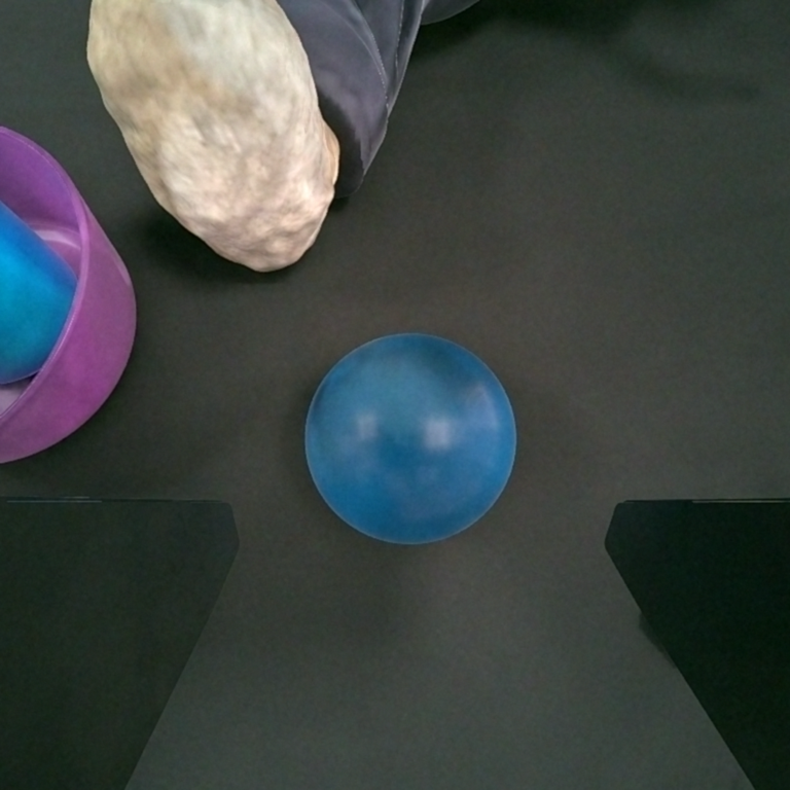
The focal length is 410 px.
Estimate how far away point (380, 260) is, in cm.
17.2
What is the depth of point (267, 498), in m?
0.152
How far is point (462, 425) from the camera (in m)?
0.099
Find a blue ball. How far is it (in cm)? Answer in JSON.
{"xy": [425, 421], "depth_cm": 9.7}
